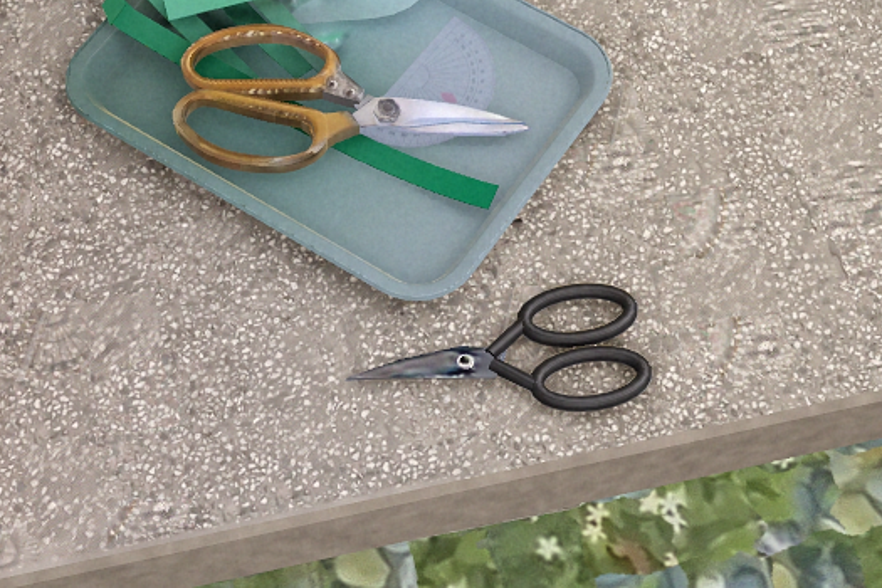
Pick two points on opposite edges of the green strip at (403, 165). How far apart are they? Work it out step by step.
Actual size ≈ 10.1 cm
Edges: (339, 141), (493, 199)
Apparent size = sqrt((493 - 339)^2 + (199 - 141)^2) = 165 px
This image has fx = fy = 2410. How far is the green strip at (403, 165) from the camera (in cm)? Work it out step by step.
Distance from the camera = focal length * actual size / apparent size = 2410 * 10.1 / 165 = 147.5 cm
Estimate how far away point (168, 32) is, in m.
1.441
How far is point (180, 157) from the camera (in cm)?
139.5
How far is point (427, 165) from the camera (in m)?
1.400
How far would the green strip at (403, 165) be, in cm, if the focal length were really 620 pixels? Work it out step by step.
Distance from the camera = focal length * actual size / apparent size = 620 * 10.1 / 165 = 38.0 cm
